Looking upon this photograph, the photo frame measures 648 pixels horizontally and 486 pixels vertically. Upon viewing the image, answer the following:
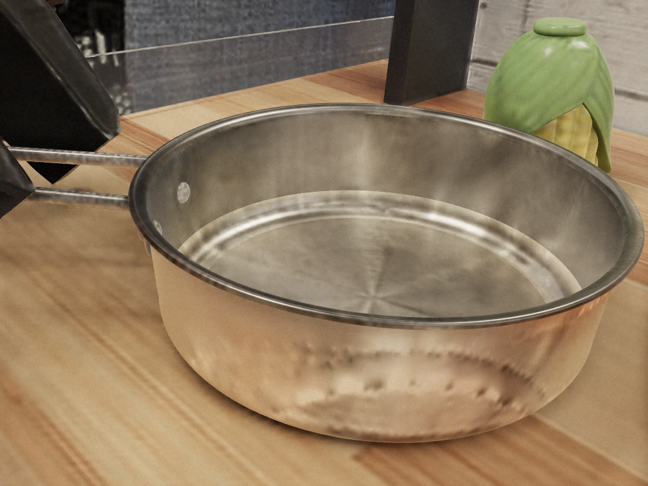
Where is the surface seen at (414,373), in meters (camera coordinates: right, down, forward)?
(0.013, 0.019, 0.096)

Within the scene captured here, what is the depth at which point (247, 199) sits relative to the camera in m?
0.168

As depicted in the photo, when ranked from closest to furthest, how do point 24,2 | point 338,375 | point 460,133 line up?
point 338,375
point 24,2
point 460,133

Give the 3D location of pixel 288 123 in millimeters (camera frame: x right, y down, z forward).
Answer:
(-9, -30, 167)

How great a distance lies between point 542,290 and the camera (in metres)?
0.149

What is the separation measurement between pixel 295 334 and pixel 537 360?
0.123ft

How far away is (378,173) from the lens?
178 mm

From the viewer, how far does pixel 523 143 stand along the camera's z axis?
0.157 m

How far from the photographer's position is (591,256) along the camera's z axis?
138mm

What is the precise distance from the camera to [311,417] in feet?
0.341

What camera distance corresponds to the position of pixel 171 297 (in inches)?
4.45

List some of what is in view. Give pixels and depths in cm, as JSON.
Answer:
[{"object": "silver metal pot", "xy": [403, 300], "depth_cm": 14.4}]

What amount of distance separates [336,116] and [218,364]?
83 mm

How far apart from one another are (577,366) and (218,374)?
0.061 meters

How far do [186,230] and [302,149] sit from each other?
3.8 cm

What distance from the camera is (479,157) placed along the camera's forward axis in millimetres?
166

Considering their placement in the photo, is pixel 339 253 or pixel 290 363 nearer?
pixel 290 363

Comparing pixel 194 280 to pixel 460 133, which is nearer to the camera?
pixel 194 280
